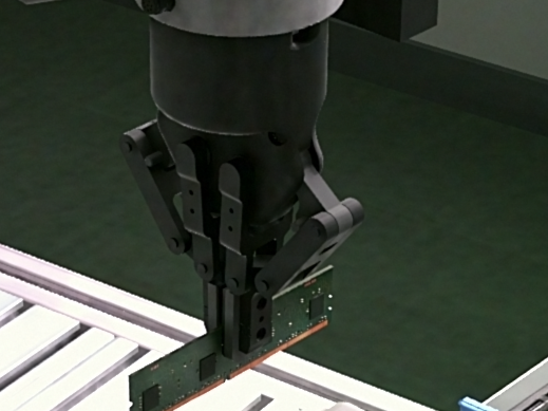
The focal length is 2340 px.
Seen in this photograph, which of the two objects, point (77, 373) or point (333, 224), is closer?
point (333, 224)

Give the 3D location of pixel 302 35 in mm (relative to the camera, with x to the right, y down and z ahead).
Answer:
(12, -70, 966)

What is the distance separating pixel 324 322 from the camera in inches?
43.56

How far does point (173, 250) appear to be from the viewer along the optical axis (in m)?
1.049

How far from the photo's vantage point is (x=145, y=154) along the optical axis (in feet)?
3.418

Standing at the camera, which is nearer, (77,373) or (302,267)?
(302,267)

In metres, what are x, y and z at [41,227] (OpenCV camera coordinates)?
(-0.301, 0.029, 3.037)

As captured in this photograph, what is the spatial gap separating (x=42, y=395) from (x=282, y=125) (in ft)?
0.981

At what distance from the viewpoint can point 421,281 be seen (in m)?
2.929

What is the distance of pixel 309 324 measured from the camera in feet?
3.602

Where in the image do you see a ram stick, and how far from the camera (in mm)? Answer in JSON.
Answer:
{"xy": [169, 380], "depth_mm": 1031}

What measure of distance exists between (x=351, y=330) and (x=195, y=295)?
0.205 meters

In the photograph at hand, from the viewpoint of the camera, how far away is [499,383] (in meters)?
2.731

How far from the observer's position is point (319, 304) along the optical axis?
3.597ft

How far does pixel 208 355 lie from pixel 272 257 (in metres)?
0.068

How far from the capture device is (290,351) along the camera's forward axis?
278.6 centimetres

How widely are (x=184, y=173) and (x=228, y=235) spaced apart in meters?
0.033

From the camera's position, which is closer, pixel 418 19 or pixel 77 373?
pixel 418 19
